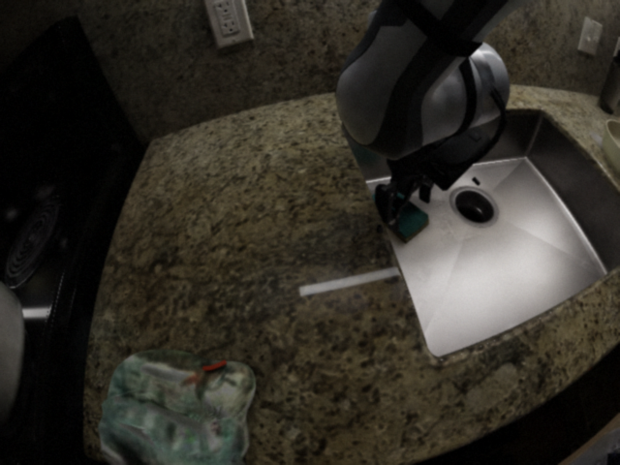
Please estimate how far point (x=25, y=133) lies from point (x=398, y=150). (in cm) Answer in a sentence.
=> My estimate is 67.4 centimeters.
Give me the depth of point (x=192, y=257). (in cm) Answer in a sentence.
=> It's roughly 31.6 centimeters from the lens.
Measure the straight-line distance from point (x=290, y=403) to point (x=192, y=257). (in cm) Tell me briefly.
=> Close to 20.6 centimeters.
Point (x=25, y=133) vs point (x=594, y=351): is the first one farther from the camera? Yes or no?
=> yes
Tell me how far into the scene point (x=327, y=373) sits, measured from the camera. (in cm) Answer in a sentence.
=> It's roughly 22.0 centimeters from the lens.
